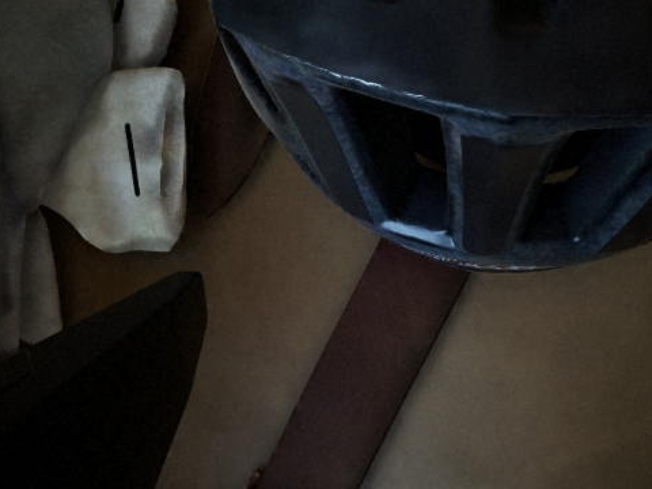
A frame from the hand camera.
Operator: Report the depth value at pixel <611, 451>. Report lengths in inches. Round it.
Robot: ~10 in.
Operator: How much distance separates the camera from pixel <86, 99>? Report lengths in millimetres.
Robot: ~319 mm.
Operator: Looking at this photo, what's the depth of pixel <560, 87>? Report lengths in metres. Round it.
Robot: ~0.13 m.
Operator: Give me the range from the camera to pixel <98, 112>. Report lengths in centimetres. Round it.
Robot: ~32 cm.
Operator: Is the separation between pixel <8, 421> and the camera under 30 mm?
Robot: No.
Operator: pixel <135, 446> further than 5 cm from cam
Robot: Yes.
